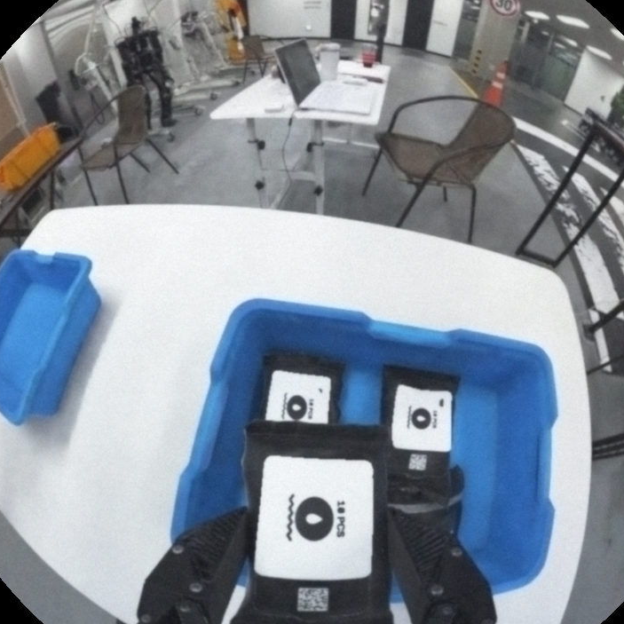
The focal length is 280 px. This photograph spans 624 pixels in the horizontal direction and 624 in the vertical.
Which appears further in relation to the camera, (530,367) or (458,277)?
(458,277)

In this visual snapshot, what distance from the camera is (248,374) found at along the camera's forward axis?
0.256 m

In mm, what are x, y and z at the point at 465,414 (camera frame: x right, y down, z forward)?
(166, 110, 264)

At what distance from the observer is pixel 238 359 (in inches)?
9.48

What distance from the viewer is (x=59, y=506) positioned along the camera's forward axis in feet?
0.653

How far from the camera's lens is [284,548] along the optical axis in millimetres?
99

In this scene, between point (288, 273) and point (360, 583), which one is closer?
point (360, 583)

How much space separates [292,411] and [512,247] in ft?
5.832

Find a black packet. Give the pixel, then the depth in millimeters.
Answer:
(296,484), 122 millimeters

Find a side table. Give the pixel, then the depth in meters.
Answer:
(74, 146), 0.834 meters

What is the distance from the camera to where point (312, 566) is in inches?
3.68

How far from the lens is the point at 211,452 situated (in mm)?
192

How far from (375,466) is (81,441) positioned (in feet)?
1.156

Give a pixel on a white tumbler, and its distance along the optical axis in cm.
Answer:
[330,54], 87.3 cm

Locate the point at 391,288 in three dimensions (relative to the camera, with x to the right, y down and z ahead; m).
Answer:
(0.101, -0.031, 0.349)

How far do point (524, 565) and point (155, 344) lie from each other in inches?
18.06

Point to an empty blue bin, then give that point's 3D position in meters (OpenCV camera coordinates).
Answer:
(56, 313), at (-0.423, 0.000, 0.338)

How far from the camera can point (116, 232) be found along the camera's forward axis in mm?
425

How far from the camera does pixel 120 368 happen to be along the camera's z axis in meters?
0.298

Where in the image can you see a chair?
[465, 164]

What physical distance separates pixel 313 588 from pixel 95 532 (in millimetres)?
306

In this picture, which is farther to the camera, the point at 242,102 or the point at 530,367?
the point at 242,102
